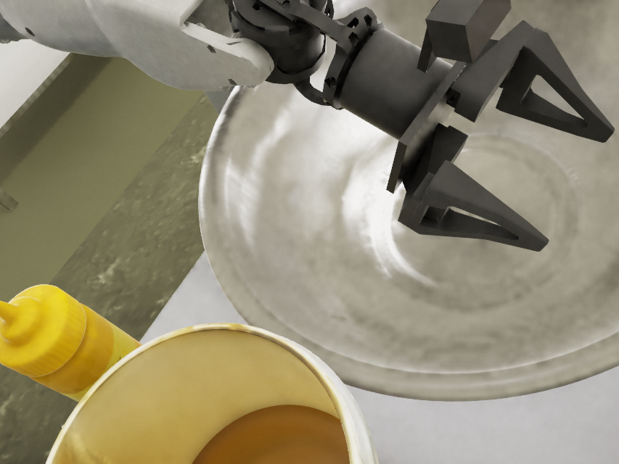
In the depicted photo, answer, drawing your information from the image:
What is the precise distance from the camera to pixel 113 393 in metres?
0.34

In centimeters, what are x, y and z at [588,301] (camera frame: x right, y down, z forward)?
(19.9, 5.0, 44.3)

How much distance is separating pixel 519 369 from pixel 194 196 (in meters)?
1.62

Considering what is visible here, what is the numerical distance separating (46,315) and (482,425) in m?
0.30

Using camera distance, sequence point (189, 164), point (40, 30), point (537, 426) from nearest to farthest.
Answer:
point (537, 426) → point (40, 30) → point (189, 164)

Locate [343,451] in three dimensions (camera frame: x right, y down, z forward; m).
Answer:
(0.022, 0.142, 0.403)

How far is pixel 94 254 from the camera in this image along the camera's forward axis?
6.181 feet

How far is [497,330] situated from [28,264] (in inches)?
71.16

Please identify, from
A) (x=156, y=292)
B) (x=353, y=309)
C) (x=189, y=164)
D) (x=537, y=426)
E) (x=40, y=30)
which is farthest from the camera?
(x=189, y=164)

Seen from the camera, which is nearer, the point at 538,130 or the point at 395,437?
the point at 395,437

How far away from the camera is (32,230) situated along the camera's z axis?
2.03 m

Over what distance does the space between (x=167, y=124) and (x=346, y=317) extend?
1736mm

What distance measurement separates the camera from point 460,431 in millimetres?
445

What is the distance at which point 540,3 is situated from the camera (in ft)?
1.70

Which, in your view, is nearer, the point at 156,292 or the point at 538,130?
the point at 538,130

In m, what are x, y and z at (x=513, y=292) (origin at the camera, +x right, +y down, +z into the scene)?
(0.159, 0.047, 0.484)

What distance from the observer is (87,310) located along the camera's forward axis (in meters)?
0.42

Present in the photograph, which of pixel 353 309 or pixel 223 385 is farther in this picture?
pixel 353 309

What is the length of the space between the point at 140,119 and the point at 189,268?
0.69 m

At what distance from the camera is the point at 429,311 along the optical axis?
49.5 centimetres

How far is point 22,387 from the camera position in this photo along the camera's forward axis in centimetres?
170.9

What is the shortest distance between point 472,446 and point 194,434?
0.19m

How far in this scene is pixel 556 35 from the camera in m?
0.52
